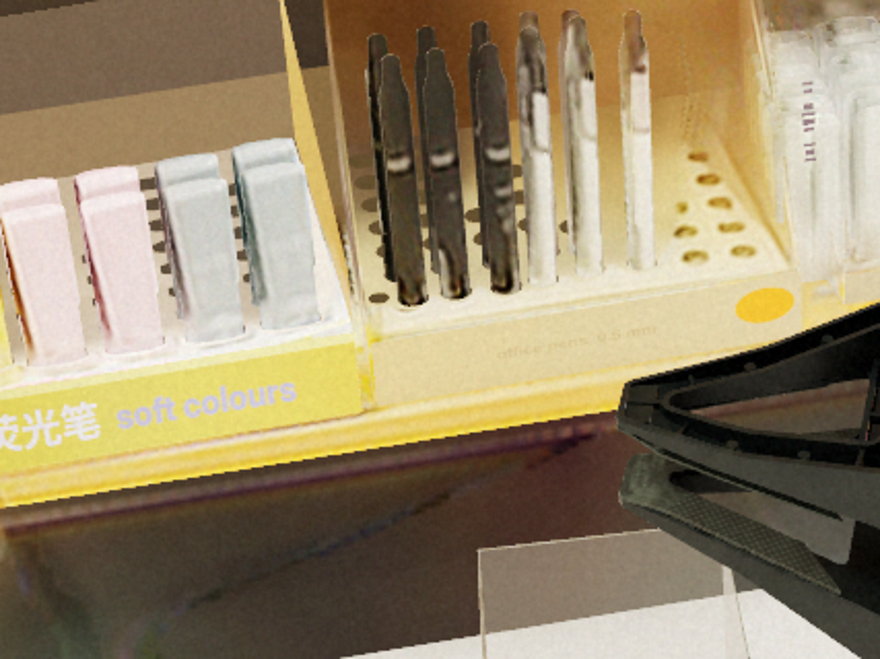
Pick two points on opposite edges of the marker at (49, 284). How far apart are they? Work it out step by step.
Actual size: about 2.1 cm
Edges: (12, 290), (75, 280)
Apparent size = sqrt((75 - 12)^2 + (290 - 280)^2) = 64 px
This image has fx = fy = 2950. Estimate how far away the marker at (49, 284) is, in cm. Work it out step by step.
Depth = focal length * actual size / apparent size = 2950 * 2.1 / 64 = 96.8 cm
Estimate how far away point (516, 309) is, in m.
1.014
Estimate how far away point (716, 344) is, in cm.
103.0
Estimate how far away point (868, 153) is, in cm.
103.3
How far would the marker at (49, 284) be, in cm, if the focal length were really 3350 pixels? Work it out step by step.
Depth = focal length * actual size / apparent size = 3350 * 2.1 / 64 = 109.9 cm
